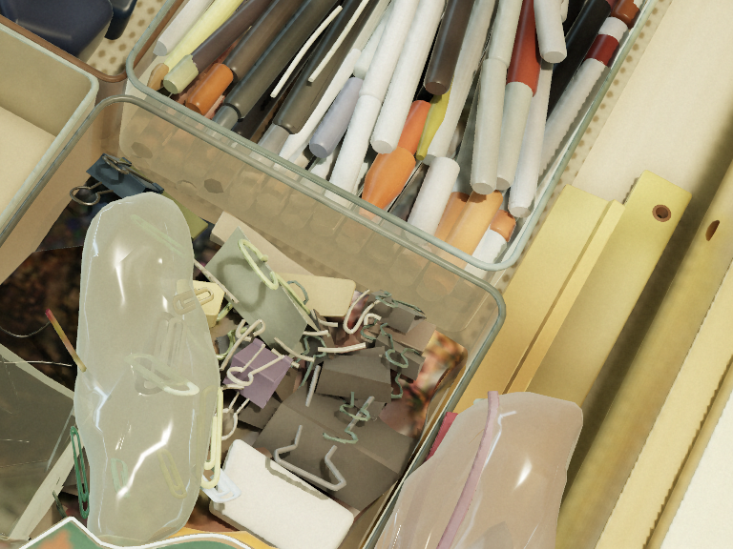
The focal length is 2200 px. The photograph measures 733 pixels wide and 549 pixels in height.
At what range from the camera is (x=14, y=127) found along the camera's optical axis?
76.4cm

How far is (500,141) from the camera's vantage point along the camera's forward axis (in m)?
0.754

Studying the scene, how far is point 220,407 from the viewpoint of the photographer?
2.187 ft

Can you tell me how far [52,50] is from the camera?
0.726 m

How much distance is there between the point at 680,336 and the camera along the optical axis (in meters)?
0.663

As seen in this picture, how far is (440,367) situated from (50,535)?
6.75 inches

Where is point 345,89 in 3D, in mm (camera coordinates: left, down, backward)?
(7, -64, -763)

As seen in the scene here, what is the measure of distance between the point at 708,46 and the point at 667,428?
0.895 feet

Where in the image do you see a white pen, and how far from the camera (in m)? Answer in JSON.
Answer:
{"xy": [423, 18], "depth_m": 0.773}

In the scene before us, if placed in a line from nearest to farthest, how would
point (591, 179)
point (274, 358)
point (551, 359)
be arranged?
1. point (274, 358)
2. point (551, 359)
3. point (591, 179)

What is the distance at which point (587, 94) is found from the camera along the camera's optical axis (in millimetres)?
786

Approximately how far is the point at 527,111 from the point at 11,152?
0.585ft

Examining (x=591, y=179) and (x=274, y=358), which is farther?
(x=591, y=179)

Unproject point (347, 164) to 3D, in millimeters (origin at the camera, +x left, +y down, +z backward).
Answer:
(6, -37, -746)

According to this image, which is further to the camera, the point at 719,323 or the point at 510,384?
the point at 510,384

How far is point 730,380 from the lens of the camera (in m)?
0.609

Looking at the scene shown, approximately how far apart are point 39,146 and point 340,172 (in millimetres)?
106

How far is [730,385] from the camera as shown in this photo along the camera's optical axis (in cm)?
60.4
